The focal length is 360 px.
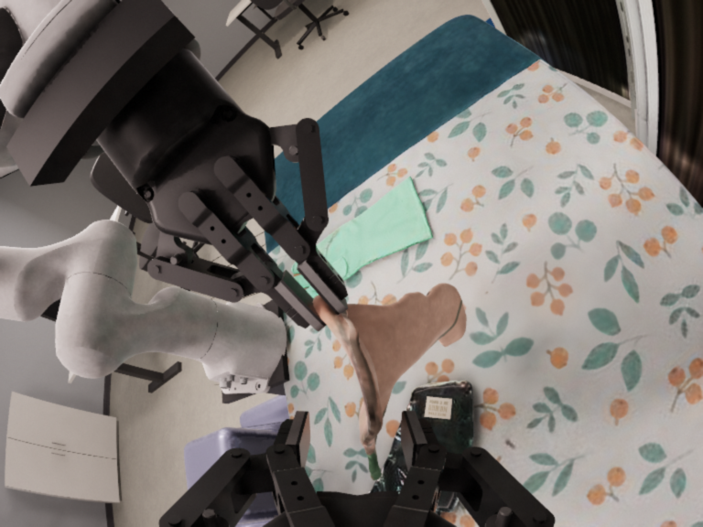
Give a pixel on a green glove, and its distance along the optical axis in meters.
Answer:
(399, 214), 0.575 meters

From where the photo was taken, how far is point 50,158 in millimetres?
103

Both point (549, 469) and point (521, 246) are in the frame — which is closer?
point (549, 469)

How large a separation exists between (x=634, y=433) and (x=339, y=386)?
41.9cm

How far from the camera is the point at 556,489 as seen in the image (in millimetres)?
293

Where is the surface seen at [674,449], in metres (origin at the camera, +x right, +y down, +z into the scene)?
(0.336, 0.194, 0.226)

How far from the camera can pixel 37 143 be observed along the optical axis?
3.87 inches

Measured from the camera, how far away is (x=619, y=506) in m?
0.239

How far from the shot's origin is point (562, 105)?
453 millimetres

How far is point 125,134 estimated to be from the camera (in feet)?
0.458

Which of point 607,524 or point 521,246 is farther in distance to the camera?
point 521,246

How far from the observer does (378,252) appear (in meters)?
0.573

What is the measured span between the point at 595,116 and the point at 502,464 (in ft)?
1.617

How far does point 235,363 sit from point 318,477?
0.234m

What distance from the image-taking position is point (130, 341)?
41.5 cm

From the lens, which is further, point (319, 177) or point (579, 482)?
point (579, 482)

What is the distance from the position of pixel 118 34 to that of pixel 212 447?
0.735 meters

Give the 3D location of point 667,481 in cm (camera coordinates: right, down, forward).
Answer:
(32.9, 22.7, 21.5)
